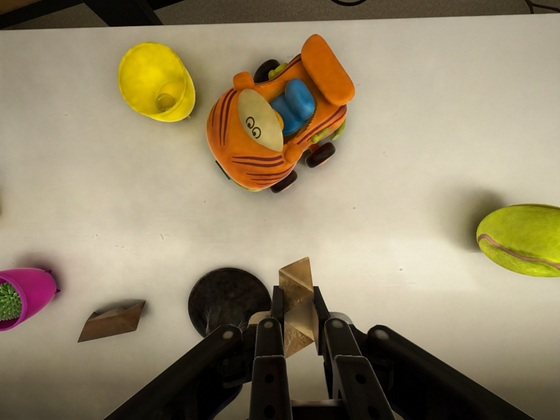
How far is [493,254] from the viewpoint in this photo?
0.16 m

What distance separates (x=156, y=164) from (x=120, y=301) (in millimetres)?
163

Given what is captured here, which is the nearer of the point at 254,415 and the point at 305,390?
the point at 254,415

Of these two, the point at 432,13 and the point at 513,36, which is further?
the point at 432,13

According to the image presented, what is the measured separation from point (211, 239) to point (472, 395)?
7.79 inches

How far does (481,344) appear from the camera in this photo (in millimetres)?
204

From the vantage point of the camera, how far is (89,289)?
0.21 m

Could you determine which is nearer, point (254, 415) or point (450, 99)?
point (254, 415)

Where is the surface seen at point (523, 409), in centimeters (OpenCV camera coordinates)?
(28.1, 23.1, 21.0)

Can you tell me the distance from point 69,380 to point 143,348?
104mm

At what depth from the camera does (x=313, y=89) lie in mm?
134

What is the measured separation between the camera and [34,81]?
0.617 ft

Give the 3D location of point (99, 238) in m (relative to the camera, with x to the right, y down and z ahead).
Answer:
(-0.200, 0.032, 0.202)

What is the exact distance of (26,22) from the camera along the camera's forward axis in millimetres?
998

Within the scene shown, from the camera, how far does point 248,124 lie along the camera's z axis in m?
0.13

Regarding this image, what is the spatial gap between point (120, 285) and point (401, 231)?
31.8 centimetres

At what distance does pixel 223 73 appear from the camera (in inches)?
7.21
